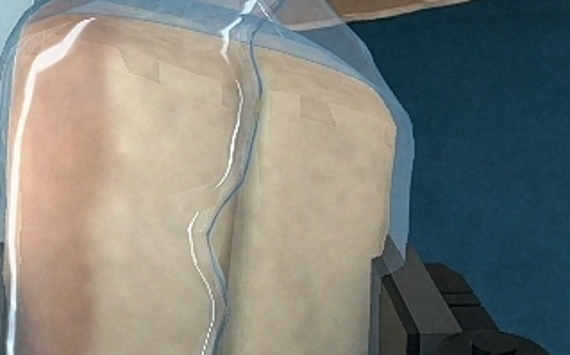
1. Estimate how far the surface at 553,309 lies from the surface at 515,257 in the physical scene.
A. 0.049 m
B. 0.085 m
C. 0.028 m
C
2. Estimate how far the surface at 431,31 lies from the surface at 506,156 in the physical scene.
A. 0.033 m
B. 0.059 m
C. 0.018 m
B
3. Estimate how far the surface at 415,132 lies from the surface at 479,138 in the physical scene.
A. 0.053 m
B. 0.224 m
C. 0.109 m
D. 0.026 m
D
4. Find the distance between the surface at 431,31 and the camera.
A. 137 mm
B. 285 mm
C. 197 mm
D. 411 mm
D
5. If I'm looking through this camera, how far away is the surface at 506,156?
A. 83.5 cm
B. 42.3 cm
B
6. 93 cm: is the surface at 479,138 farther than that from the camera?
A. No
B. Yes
A
